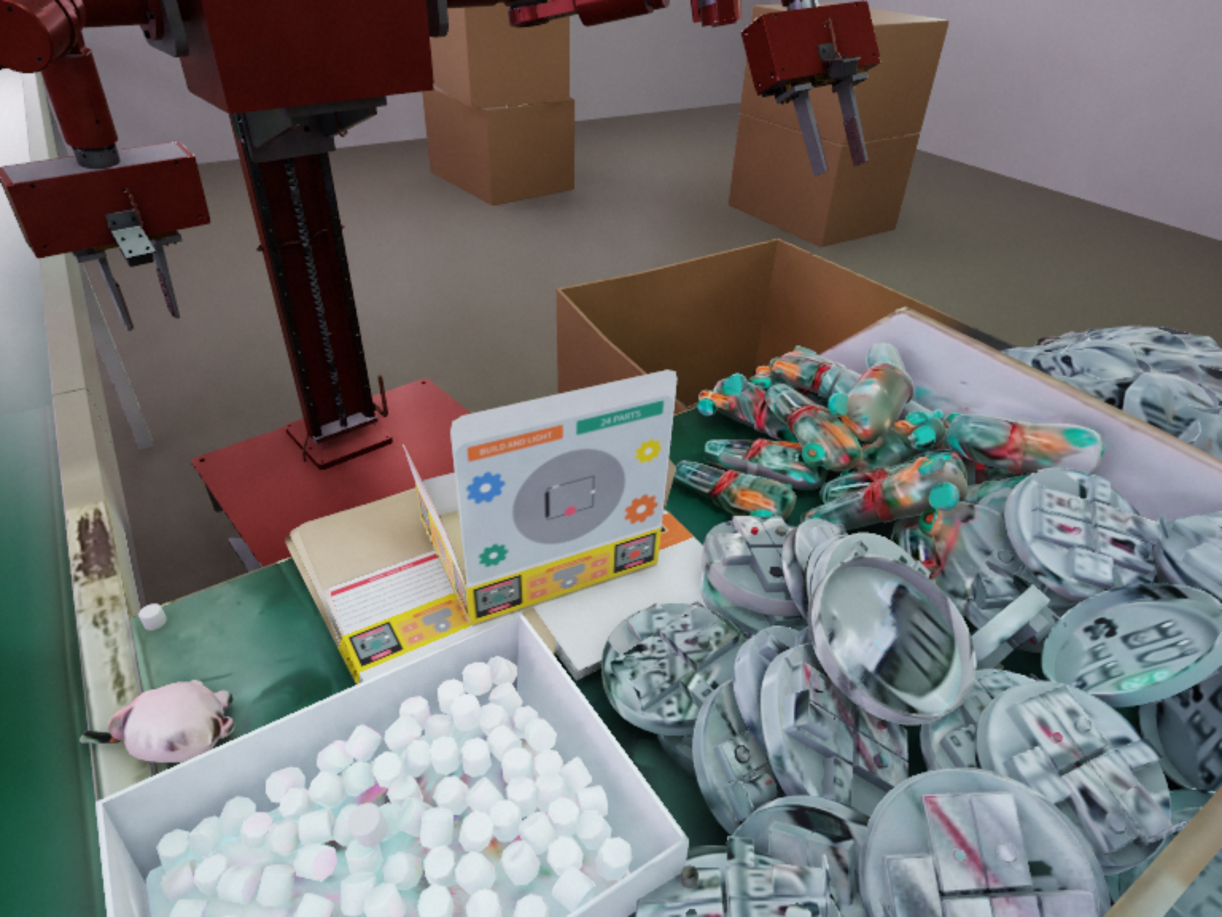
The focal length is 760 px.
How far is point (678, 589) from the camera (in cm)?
65.0
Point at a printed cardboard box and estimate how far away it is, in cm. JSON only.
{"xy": [506, 526], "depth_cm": 56.6}
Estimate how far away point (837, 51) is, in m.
0.901
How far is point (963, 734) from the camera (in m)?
0.478
